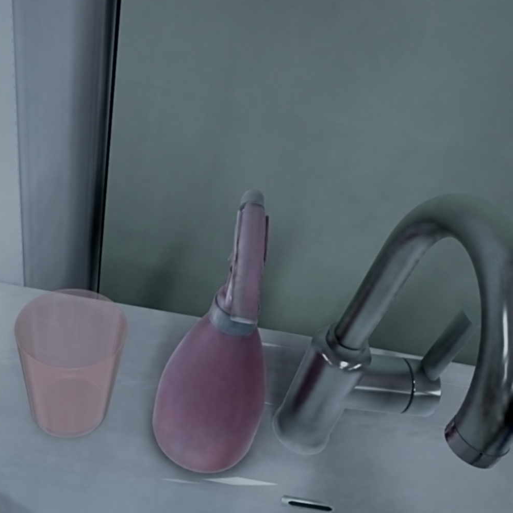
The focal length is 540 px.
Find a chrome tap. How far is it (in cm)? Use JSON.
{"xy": [358, 379], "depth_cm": 39.1}
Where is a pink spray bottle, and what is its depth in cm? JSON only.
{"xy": [225, 398], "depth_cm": 36.6}
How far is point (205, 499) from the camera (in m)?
0.422
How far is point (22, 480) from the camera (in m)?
0.425
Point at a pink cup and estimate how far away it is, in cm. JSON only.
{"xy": [87, 347], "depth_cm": 44.8}
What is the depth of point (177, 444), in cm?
39.9
